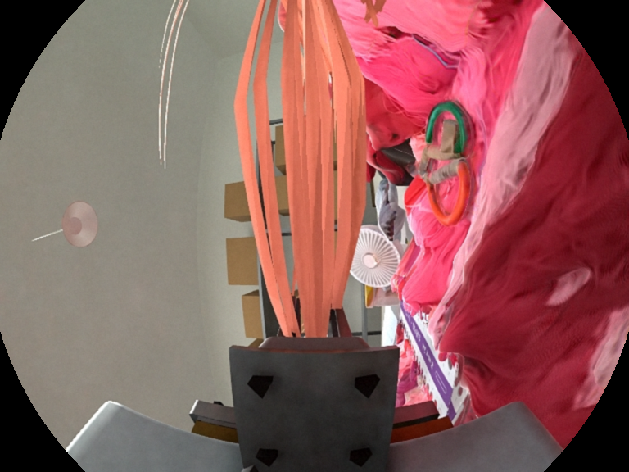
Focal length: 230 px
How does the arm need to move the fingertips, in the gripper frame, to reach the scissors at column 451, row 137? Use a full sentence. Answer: To touch the scissors at column 451, row 137, the robot must shift its gripper 11.4cm to the right, 13.0cm up and 3.6cm forward.
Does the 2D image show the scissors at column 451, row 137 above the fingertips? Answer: Yes.
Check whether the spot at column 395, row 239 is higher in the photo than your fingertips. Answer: Yes.
